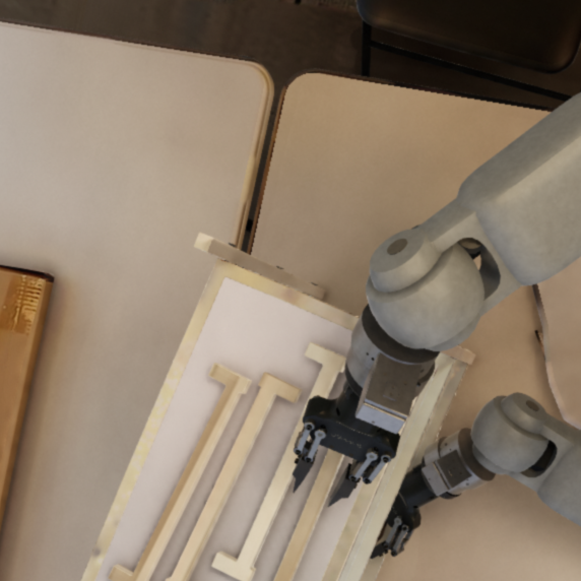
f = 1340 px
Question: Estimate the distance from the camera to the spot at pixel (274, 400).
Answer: Its depth is about 4.6ft.

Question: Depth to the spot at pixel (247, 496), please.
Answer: Close to 4.6ft.

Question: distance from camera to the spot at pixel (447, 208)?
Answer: Looks like 3.6ft.

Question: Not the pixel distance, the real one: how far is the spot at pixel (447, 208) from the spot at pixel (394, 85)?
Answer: Somewhere around 3.0ft.

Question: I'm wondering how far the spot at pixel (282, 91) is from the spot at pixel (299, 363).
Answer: 2.4ft

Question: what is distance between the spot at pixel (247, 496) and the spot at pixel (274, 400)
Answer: About 0.3ft.

